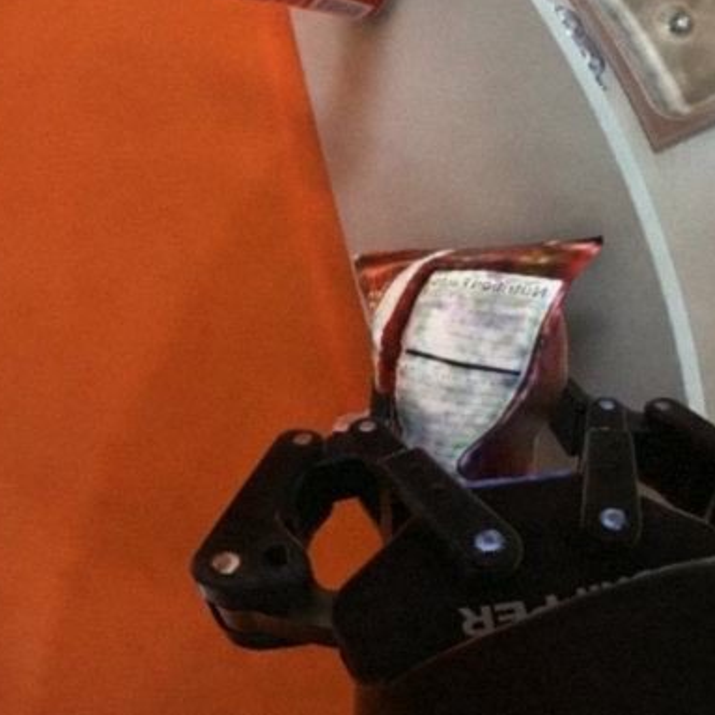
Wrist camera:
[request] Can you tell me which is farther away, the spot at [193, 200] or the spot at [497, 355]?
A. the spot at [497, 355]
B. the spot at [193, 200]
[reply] B. the spot at [193, 200]
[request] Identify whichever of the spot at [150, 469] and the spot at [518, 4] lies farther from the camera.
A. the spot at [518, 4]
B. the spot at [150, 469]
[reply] B. the spot at [150, 469]
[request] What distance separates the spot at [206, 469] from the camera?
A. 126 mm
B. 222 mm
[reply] B. 222 mm
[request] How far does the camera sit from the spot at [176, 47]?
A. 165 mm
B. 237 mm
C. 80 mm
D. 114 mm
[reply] B. 237 mm
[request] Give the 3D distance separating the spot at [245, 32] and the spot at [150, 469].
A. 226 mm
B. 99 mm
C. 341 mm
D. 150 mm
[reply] C. 341 mm
